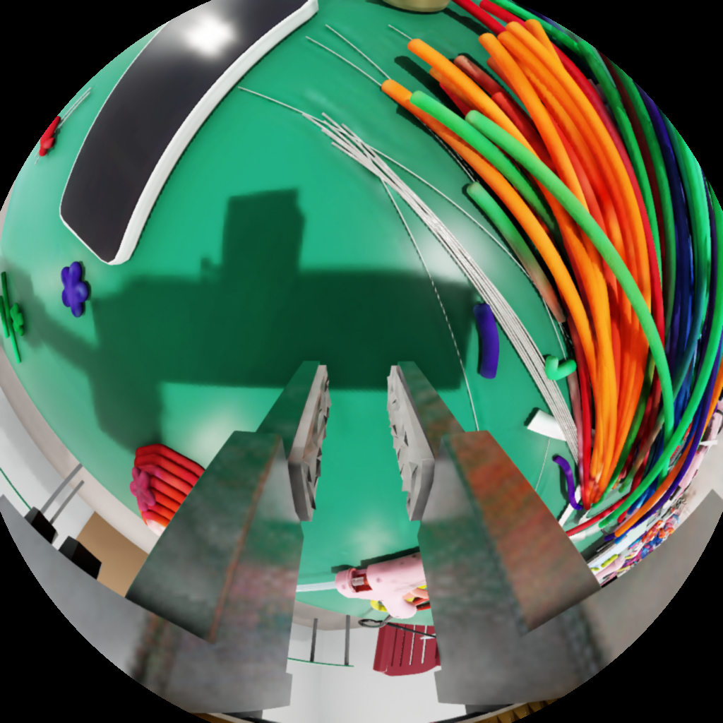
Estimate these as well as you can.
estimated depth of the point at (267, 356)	107 mm.
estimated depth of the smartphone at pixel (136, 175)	63 mm.
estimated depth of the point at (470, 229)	86 mm.
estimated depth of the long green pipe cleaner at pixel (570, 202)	57 mm.
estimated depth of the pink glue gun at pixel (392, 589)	157 mm.
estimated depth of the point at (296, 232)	87 mm.
